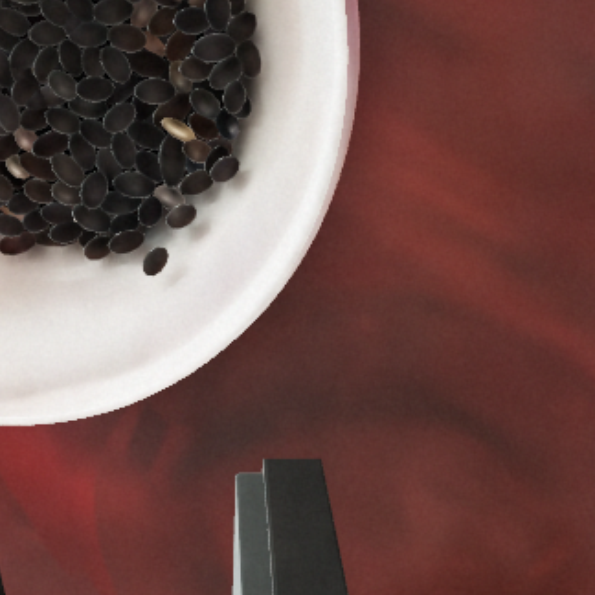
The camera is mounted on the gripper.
the surface at (x=505, y=526) offset left or right of the gripper = Right: 0.080 meters.
fingertips to the surface at (x=505, y=526) along approach axis = 0.081 meters.
